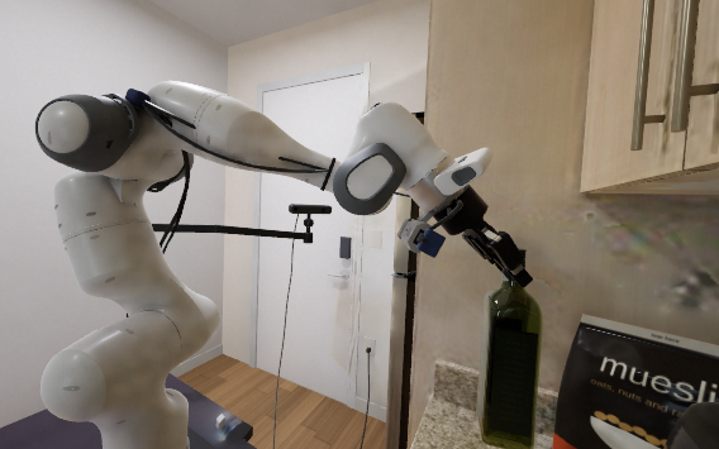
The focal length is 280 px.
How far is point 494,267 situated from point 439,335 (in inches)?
9.88

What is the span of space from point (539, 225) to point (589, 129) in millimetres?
233

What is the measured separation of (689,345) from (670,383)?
0.075 meters

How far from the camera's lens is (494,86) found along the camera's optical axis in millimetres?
696

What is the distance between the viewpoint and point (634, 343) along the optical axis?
51.3 cm

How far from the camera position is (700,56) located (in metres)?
0.251

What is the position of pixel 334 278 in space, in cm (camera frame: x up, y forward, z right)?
(-39.1, 202.5, -16.9)

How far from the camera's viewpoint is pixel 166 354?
431 mm

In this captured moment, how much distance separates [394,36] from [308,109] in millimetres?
774

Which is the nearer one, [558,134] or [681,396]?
[681,396]

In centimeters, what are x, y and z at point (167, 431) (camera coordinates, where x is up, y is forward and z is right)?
(-32.4, 45.0, -29.8)

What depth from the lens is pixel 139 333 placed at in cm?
41.0

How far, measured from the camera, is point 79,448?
26.60 inches

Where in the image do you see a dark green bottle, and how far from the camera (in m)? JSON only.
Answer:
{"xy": [509, 383], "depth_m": 0.417}

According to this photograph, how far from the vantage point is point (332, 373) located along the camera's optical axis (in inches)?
81.65

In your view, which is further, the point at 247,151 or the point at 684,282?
the point at 684,282

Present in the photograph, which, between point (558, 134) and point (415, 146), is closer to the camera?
point (415, 146)

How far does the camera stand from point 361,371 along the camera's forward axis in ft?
6.437
